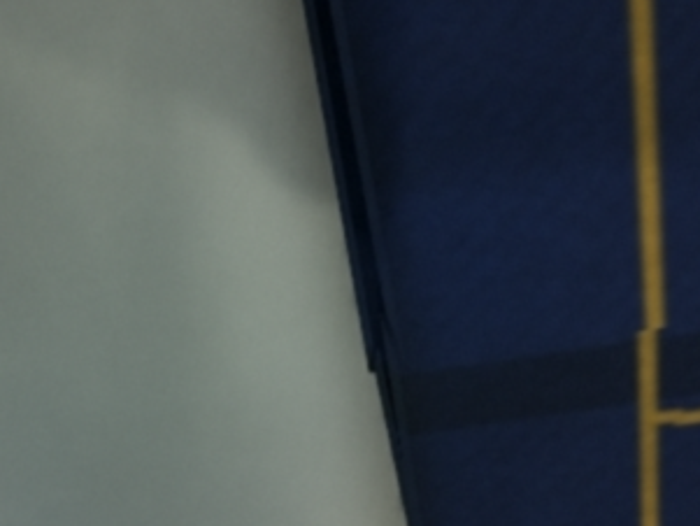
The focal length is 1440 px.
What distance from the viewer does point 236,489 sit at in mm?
195

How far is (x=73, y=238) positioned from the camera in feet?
0.56

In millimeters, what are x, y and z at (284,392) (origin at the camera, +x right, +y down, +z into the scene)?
(-8, 17, 186)

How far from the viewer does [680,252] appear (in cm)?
16.6

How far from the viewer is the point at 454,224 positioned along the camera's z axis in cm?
16.2

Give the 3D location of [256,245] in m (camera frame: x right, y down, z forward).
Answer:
(-0.011, -0.002, 0.173)

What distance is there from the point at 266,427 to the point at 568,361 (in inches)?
1.63

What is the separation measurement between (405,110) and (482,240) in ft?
0.06

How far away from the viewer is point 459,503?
18.6 centimetres

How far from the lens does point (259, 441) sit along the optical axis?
0.19 meters

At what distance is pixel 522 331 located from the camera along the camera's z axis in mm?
171

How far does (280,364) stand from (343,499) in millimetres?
25

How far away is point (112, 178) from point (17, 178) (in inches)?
0.44

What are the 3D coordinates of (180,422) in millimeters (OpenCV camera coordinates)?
(-22, 21, 188)

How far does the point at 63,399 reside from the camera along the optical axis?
0.18 meters

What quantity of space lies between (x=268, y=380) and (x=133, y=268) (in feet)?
0.08

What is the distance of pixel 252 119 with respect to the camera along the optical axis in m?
0.16
